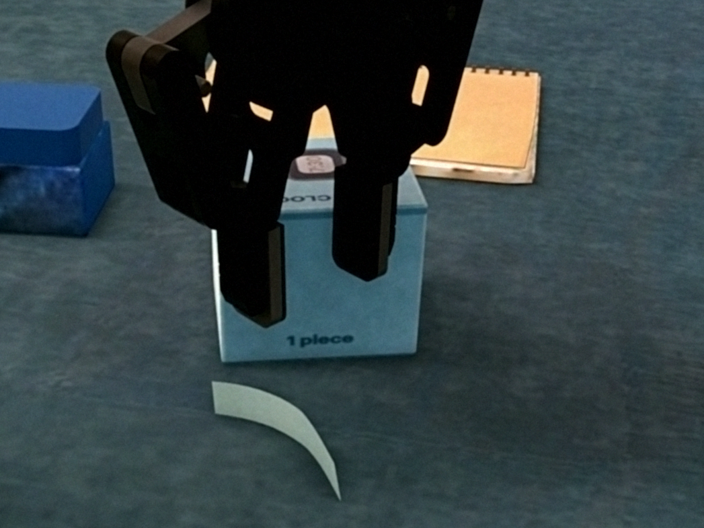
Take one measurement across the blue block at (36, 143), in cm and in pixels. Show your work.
Physical size ≈ 7.9 cm
Endpoints: (32, 233), (39, 83)
Size in the image = √((39 − 32)² + (233 − 83)²) = 150 px
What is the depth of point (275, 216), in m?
0.37
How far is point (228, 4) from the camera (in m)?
0.33
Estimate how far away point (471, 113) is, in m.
0.70
